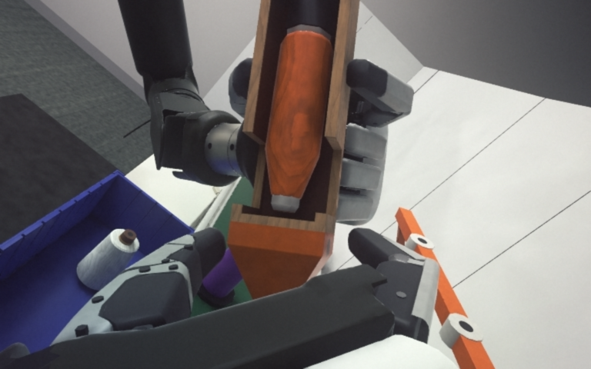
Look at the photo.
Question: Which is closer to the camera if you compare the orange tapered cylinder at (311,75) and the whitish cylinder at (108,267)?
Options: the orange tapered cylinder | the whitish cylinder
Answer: the orange tapered cylinder

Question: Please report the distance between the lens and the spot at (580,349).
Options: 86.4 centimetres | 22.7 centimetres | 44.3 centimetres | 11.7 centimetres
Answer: 44.3 centimetres

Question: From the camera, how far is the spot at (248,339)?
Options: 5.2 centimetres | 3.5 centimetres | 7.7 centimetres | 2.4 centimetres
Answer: 7.7 centimetres

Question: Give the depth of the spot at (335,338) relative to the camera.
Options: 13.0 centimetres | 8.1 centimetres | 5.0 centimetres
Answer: 8.1 centimetres

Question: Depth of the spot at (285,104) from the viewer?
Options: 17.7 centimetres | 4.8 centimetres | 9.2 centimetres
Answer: 17.7 centimetres

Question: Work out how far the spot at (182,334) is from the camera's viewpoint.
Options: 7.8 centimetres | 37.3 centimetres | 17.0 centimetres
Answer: 7.8 centimetres

